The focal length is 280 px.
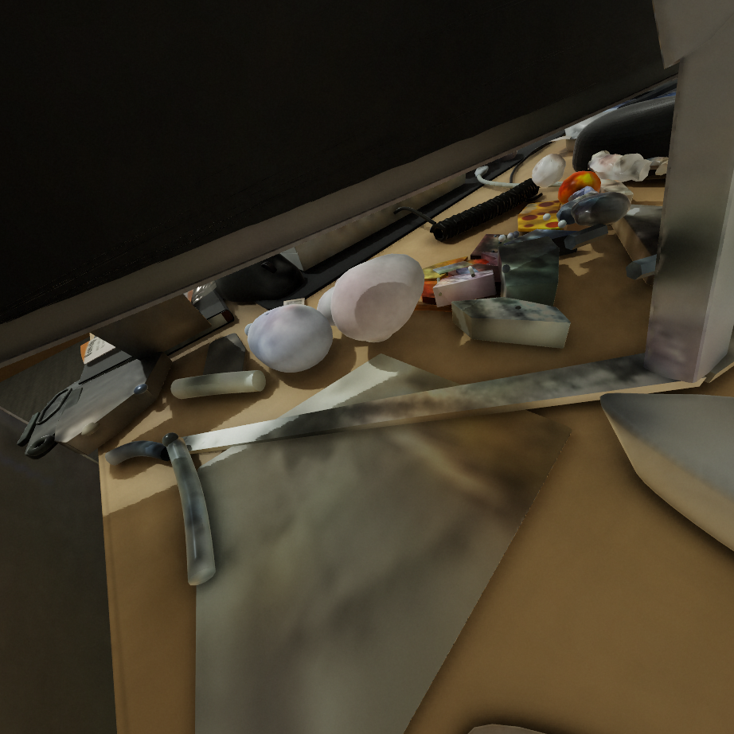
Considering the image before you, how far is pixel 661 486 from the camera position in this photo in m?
0.100

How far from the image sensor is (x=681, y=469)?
0.279 ft

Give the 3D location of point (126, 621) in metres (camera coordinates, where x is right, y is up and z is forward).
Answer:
(-0.103, -0.108, 0.126)

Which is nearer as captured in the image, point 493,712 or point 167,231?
point 493,712

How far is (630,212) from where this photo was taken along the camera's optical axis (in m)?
0.227

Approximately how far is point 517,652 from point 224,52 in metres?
0.217

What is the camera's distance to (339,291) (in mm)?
180

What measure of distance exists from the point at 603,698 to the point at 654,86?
14.59 inches

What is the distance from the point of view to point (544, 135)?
0.175 meters

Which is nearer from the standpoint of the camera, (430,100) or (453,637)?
(453,637)

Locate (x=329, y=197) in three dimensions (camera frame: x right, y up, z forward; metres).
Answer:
(-0.020, 0.090, 0.142)

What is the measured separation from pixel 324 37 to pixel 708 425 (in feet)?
0.611

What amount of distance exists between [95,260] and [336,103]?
0.124 m

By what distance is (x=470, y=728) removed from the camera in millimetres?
84

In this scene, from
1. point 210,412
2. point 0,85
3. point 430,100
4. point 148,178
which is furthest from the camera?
point 210,412

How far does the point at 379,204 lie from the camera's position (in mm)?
154

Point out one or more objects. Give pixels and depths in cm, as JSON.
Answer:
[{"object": "pale blue toy", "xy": [300, 347], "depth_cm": 18.8}, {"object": "dark green block", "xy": [533, 274], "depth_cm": 18.5}, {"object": "pinkish-white toy", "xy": [361, 292], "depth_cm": 17.1}, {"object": "grey-green sheet", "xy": [383, 544], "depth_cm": 11.9}, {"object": "grey-green block", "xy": [471, 318], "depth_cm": 18.1}]

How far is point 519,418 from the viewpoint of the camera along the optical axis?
0.142 metres
